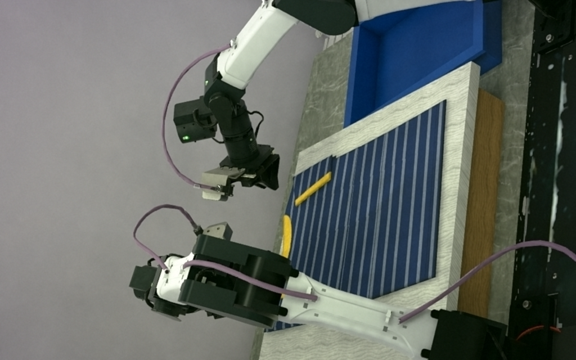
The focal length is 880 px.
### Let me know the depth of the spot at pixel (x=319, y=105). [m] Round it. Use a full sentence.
Seen from the camera, the spot at pixel (x=319, y=105) lies at a depth of 2.0 meters.

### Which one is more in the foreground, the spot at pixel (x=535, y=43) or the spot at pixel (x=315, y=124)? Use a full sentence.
For the spot at pixel (x=535, y=43) versus the spot at pixel (x=315, y=124), closer to the camera is the spot at pixel (x=535, y=43).

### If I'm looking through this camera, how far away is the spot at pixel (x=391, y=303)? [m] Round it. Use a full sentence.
Along the camera's viewing axis, the spot at pixel (x=391, y=303) is 1.3 meters out.

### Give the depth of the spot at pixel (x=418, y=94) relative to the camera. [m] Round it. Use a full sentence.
The spot at pixel (x=418, y=94) is at a depth of 1.5 meters.

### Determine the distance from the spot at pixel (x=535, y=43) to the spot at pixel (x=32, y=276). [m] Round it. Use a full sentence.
A straight line from the spot at pixel (x=535, y=43) to the spot at pixel (x=32, y=276) would be 1.0 meters long.

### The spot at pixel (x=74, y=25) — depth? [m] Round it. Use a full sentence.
The depth of the spot at pixel (x=74, y=25) is 1.8 meters.

